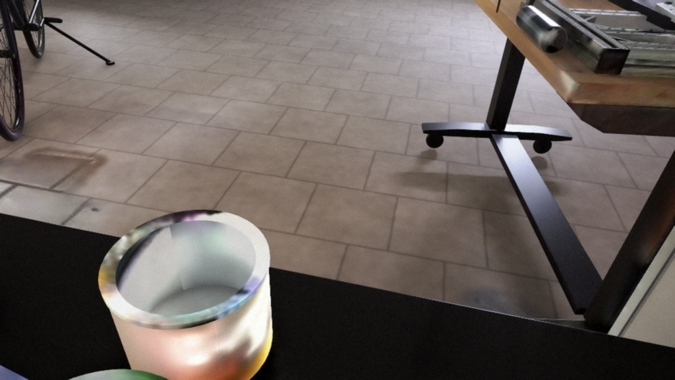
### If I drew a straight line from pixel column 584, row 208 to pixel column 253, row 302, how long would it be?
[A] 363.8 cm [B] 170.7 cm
[B]

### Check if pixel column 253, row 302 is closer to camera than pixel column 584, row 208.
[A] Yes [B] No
[A]

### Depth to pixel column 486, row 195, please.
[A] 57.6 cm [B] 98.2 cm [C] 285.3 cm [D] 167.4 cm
[D]

